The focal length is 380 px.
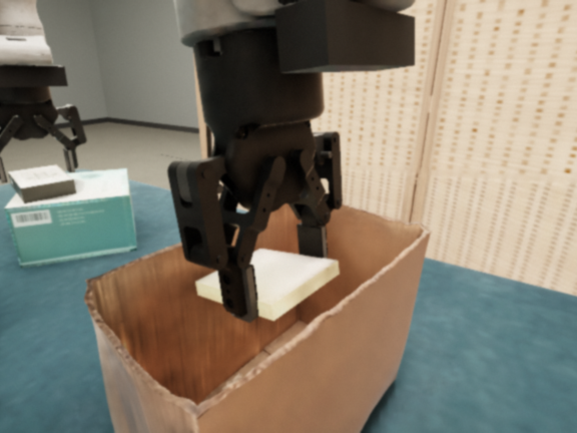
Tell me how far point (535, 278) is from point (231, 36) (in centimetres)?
107.8

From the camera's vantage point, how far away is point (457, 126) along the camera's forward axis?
3.409ft

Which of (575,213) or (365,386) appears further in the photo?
(575,213)

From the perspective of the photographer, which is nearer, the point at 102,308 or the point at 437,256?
the point at 102,308

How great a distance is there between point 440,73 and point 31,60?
0.94 m

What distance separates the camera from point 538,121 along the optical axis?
0.91m

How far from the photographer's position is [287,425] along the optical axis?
197mm

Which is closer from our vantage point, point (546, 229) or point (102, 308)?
point (102, 308)

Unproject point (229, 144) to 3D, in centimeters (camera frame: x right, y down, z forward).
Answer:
(-3.3, -4.0, 20.9)

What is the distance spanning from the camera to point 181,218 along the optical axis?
0.674ft

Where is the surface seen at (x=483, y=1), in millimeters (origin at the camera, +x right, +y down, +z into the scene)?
(467, -515, 923)

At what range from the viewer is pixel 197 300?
29.7 cm

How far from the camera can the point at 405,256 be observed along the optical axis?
26.4 cm

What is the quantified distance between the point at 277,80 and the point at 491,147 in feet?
3.15

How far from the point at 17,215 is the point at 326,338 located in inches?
20.18

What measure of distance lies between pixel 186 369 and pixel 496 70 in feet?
3.25

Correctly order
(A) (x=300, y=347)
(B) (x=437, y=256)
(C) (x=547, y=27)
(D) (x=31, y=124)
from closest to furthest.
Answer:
(A) (x=300, y=347)
(D) (x=31, y=124)
(C) (x=547, y=27)
(B) (x=437, y=256)

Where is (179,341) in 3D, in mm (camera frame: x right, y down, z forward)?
(-85, 97, 293)

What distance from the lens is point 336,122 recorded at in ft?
4.27

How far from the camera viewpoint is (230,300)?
0.769 ft

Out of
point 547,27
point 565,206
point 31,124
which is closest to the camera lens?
point 31,124

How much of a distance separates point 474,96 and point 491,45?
121 mm

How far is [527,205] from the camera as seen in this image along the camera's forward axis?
0.97 m
